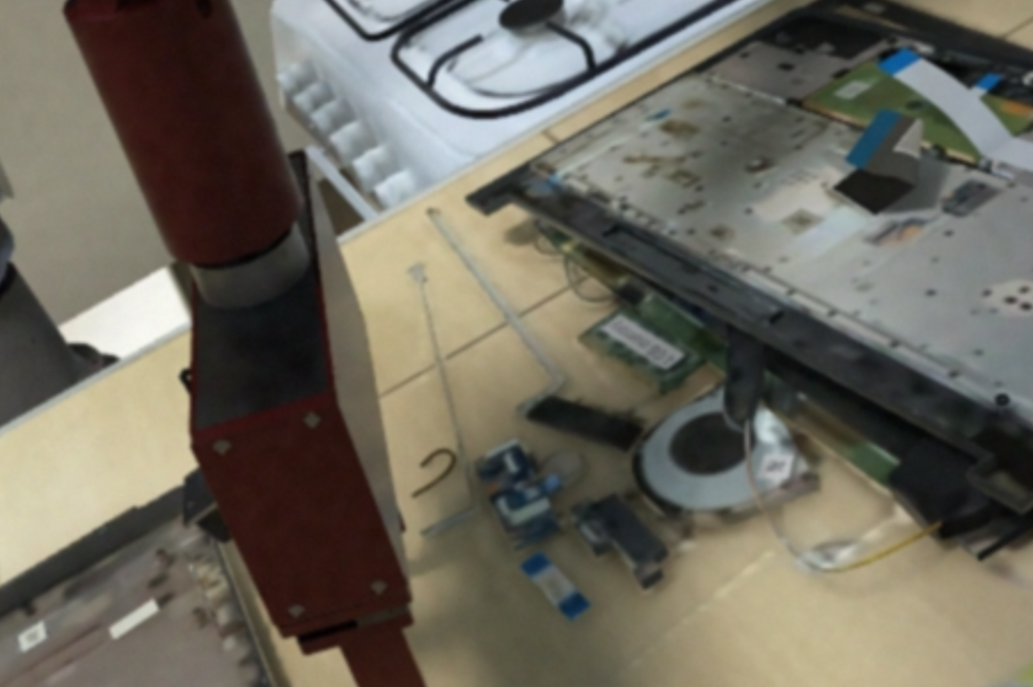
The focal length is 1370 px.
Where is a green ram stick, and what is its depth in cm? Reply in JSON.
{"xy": [669, 369], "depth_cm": 63.2}
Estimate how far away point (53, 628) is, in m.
0.65
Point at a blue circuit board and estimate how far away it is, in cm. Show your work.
Pixel: (532, 493)
Edge pixels: (492, 505), (581, 461)
Size in pixels = √((581 − 492)² + (505 − 461)²) = 99 px
Actual size ≈ 4.4 cm
Depth = focal length × actual size / size in pixels = 1370 × 4.4 / 99 = 60.9 cm
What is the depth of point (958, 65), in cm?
71.4
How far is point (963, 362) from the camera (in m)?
0.53
